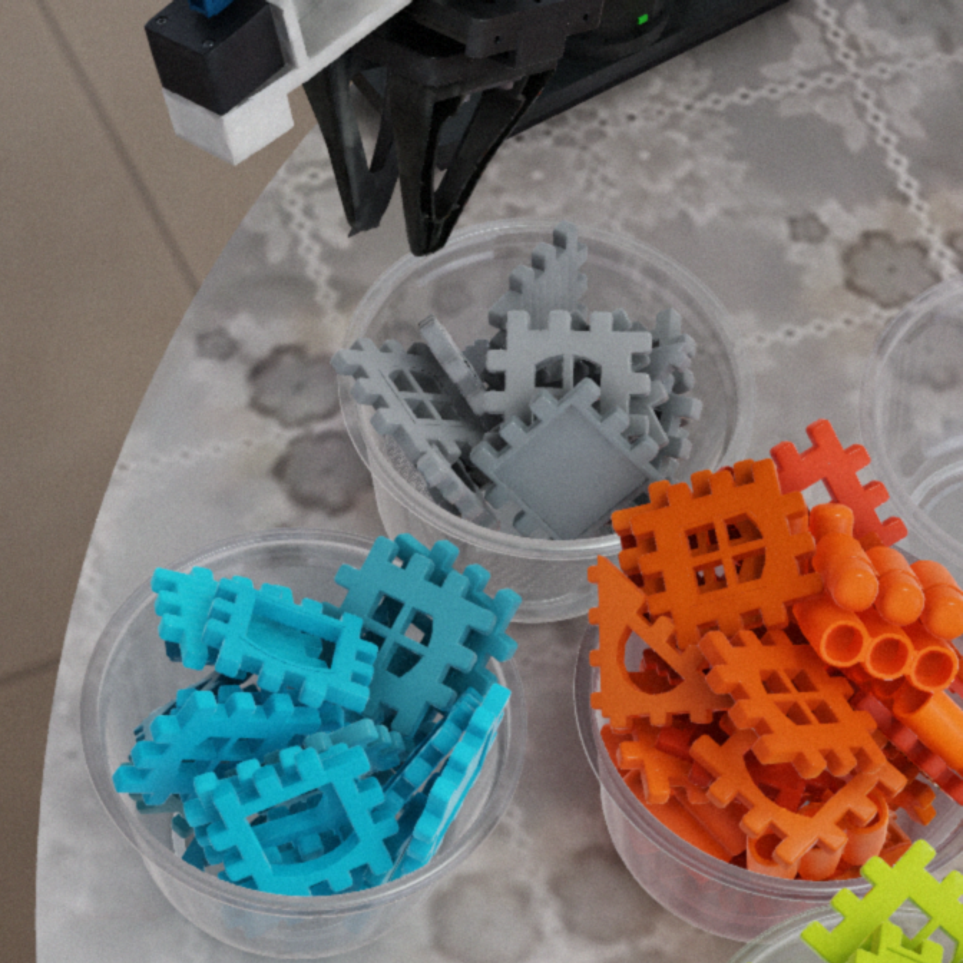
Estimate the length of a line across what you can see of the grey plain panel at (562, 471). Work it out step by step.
Physical size ≈ 5.0 cm
Edge pixels: (518, 511), (627, 414)
Size in pixels = √((627 - 518)² + (511 - 414)²) = 146 px
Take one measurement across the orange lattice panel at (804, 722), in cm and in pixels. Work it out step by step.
Physical size ≈ 5.5 cm
Edge pixels: (743, 630), (839, 775)
Size in pixels = √((839 - 743)² + (775 - 630)²) = 174 px
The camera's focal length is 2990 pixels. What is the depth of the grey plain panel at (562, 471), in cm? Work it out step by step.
Distance = focal length × physical size / size in pixels = 2990 × 5.0 / 146 = 102.4 cm
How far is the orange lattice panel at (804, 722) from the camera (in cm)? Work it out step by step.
Distance = focal length × physical size / size in pixels = 2990 × 5.5 / 174 = 94.5 cm
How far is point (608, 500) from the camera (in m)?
1.00
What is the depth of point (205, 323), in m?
1.14
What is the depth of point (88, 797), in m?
1.03
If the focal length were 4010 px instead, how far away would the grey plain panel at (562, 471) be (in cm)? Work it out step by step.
Distance = focal length × physical size / size in pixels = 4010 × 5.0 / 146 = 137.3 cm
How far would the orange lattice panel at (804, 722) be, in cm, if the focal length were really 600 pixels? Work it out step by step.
Distance = focal length × physical size / size in pixels = 600 × 5.5 / 174 = 19.0 cm
